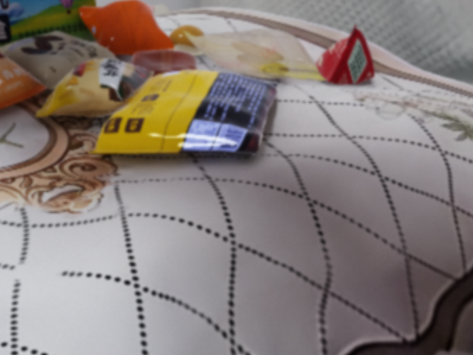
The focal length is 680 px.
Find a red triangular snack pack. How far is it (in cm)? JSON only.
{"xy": [335, 60], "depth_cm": 62.5}
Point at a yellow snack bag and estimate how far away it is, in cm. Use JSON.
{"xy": [111, 88], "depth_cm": 52.5}
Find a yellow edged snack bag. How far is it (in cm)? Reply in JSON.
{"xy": [248, 56], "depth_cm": 60.3}
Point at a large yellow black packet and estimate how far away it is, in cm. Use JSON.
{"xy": [192, 121], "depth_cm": 47.8}
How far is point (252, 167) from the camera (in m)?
0.44
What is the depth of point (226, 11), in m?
0.83
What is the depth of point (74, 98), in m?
0.54
